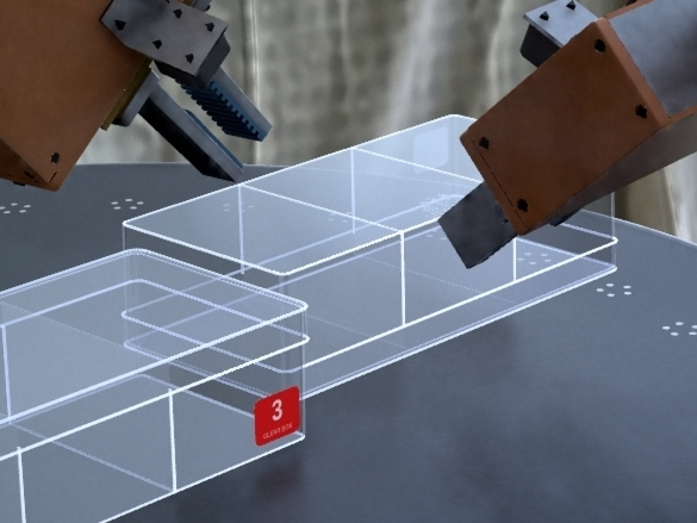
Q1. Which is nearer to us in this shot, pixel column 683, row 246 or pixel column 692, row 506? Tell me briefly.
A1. Pretty sure it's pixel column 692, row 506.

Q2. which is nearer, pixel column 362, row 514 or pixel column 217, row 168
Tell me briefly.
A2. Pixel column 362, row 514 is closer.

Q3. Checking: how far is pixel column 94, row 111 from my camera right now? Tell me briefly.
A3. I'd estimate 1095 mm.

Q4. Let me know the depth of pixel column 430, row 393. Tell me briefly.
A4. I'd estimate 1063 mm.

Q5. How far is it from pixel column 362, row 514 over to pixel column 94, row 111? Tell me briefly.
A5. Just about 231 mm.

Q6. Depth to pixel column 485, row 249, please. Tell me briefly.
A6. Roughly 1057 mm from the viewpoint.

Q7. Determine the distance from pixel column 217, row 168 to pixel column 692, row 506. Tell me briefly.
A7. I'd say 303 mm.

